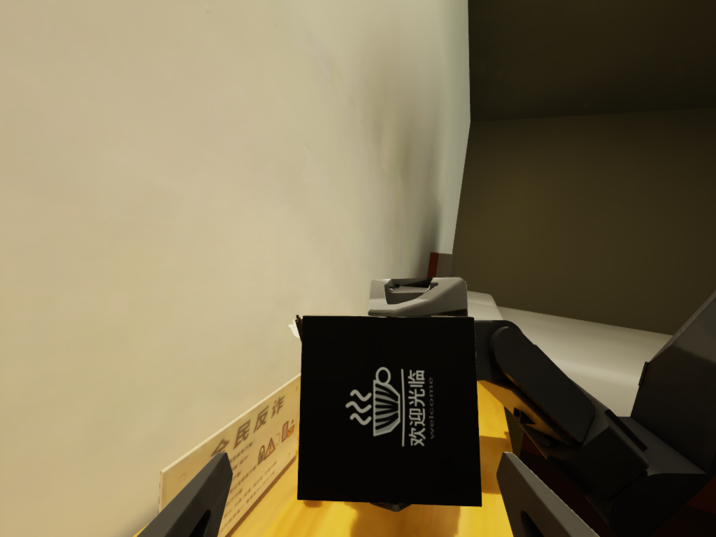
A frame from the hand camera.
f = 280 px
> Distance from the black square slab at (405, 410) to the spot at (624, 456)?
Around 0.338 m.
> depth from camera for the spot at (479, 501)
Around 0.117 m.
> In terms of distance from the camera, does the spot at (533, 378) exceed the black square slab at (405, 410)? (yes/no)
Yes.
